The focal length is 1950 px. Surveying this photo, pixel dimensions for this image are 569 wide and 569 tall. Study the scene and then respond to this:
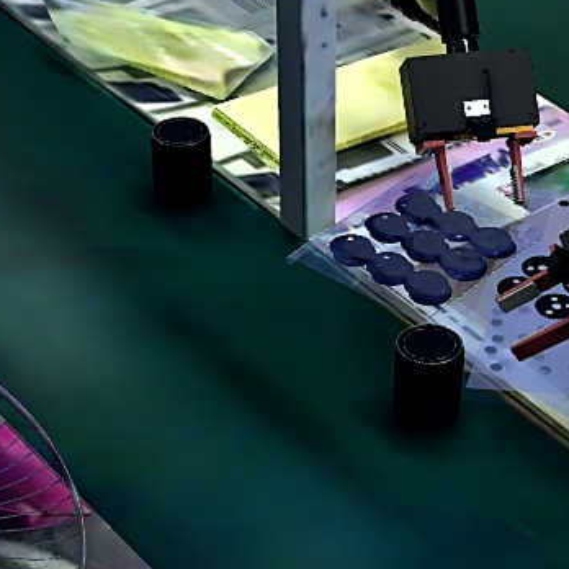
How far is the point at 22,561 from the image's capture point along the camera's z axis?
1.782 meters

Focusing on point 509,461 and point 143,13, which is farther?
point 143,13

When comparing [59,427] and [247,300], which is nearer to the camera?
[59,427]

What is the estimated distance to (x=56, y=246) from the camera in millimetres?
2205

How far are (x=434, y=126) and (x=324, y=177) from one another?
0.137 m

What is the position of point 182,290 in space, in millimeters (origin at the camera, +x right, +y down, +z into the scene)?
(-112, 6, 2135)

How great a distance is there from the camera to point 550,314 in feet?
6.809

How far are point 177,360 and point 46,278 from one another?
0.691ft

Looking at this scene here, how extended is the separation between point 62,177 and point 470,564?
2.595 feet

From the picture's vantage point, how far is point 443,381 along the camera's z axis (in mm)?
1901

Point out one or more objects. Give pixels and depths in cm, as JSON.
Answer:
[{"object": "black speaker", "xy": [175, 188], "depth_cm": 224.6}, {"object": "black cylinder", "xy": [429, 368], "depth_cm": 189.0}, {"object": "yellow wrapping", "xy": [167, 36], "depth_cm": 255.7}]

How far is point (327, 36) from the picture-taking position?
6.783 feet

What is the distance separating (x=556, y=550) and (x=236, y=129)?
2.608 ft

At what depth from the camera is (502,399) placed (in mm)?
1978

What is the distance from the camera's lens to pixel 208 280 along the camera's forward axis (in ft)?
7.053

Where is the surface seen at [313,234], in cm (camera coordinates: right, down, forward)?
(3.2, -5.6, 220.1)

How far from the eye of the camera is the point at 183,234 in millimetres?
2223

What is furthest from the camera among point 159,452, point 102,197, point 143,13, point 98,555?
point 143,13
